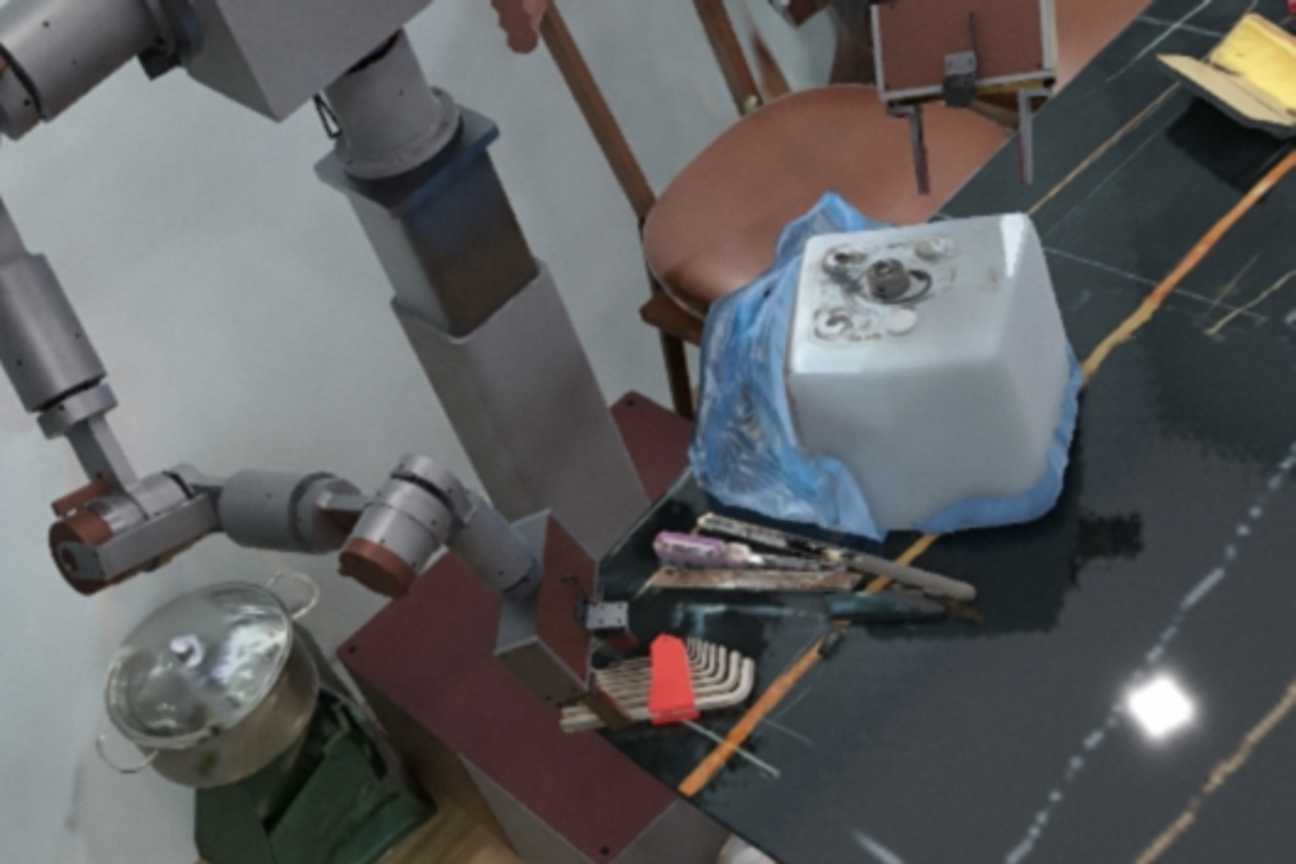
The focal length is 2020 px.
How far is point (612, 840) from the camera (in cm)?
240.4
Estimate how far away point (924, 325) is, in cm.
177.3
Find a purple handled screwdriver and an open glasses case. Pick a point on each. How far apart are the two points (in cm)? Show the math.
Purple handled screwdriver: at (668, 541), depth ≈ 195.8 cm
Open glasses case: at (1248, 69), depth ≈ 214.1 cm
Gap across the image ≈ 80.5 cm
Depth gap = 214.1 − 195.8 = 18.3 cm
Total distance = √(gap across the image² + depth gap²) = √(80.5² + 18.3²) = 82.6 cm
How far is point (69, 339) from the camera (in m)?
1.826
